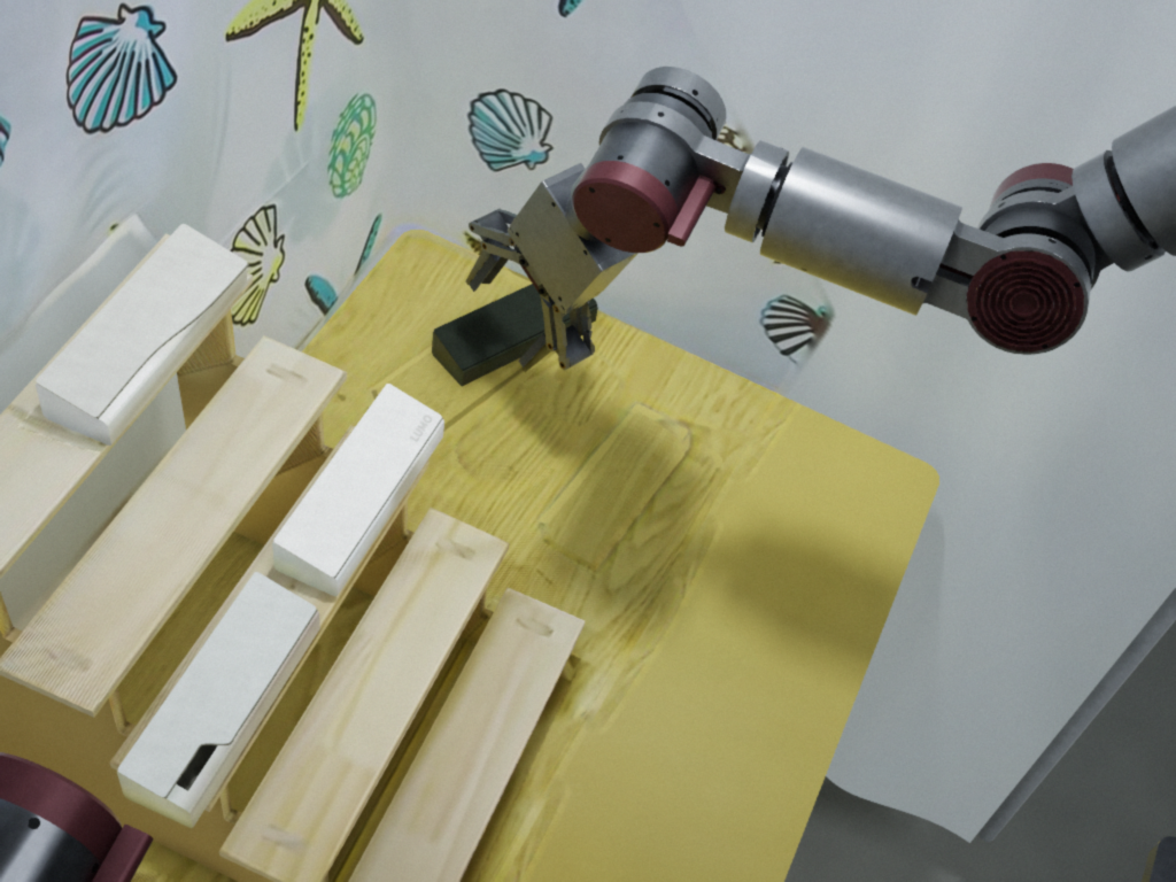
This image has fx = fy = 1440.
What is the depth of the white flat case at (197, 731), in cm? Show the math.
Actual span: about 15.8 cm
Endpoints: (148, 808), (288, 590)
Span in the image = sqrt((288 - 148)^2 + (808 - 590)^2) = 259 px
Distance = focal length * actual span / span in the image = 1440 * 15.8 / 259 = 87.8 cm
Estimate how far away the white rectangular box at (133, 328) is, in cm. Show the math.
Actual span: about 5.8 cm
Endpoints: (105, 304), (177, 366)
Span in the image = sqrt((177 - 105)^2 + (366 - 304)^2) = 95 px
Distance = focal length * actual span / span in the image = 1440 * 5.8 / 95 = 87.9 cm
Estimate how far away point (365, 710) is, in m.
0.983
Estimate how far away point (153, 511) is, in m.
0.920
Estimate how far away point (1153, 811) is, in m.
1.969
